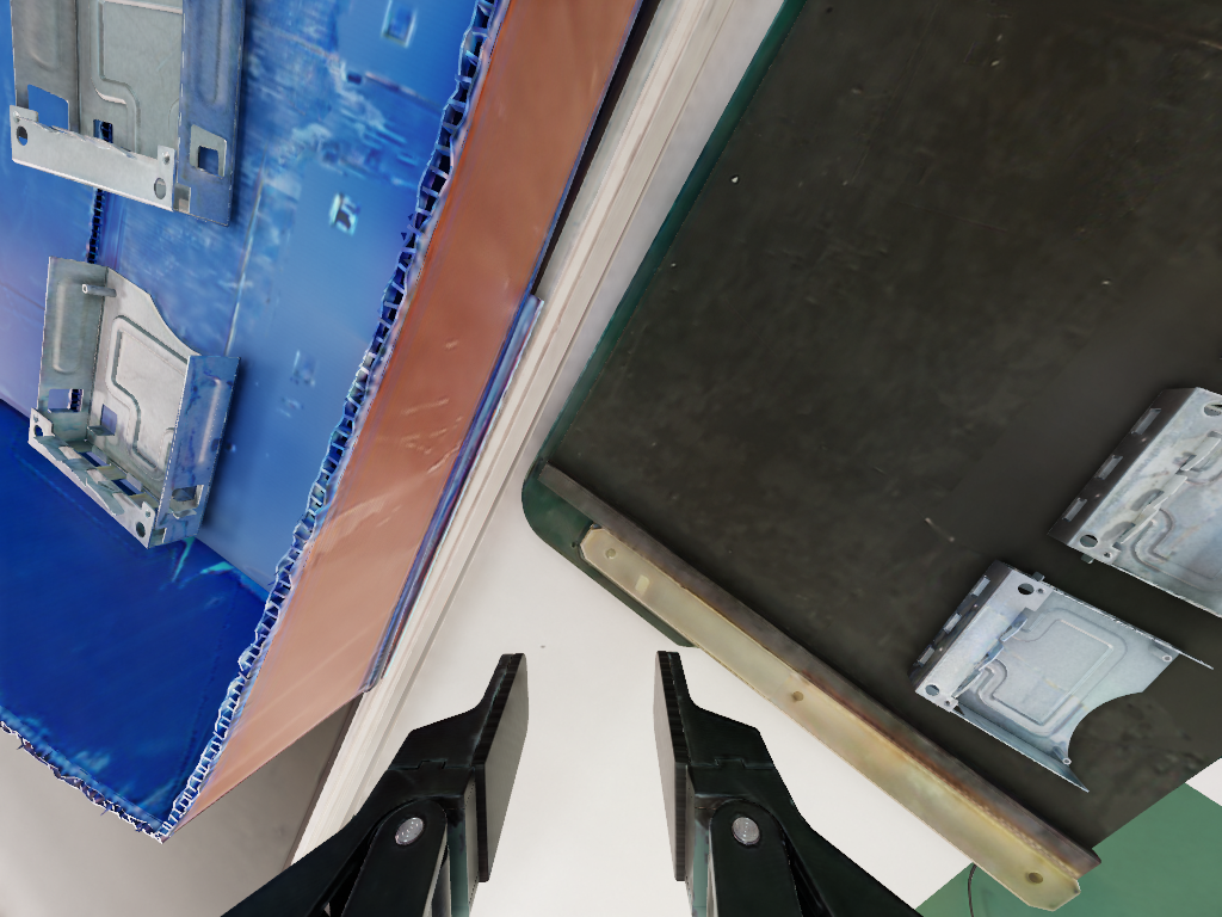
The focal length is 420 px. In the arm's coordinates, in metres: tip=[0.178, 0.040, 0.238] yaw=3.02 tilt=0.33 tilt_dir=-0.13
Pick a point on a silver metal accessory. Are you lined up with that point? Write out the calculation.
Silver metal accessory: pixel (66, 47)
Where the gripper would land: (706, 494)
Offset right in the picture: about -0.287 m
Offset up in the picture: about 0.248 m
Picture right, in the arm's axes = (cos(yaw), sin(yaw)) = (cos(3.02), sin(3.02)) = (-0.993, 0.121)
Picture up, in the arm's axes = (-sin(yaw), cos(yaw)) = (-0.121, -0.993)
Move = offset right * picture right + offset up * picture up = -0.287 * (-0.993, 0.121) + 0.248 * (-0.121, -0.993) = (0.255, -0.281) m
Target = tip + move = (0.178, 0.040) + (0.255, -0.281) = (0.433, -0.241) m
Distance to move = sqrt(0.255^2 + (-0.281)^2) = 0.379 m
Lined up (within 0.02 m)? 0.379 >= 0.02, so no
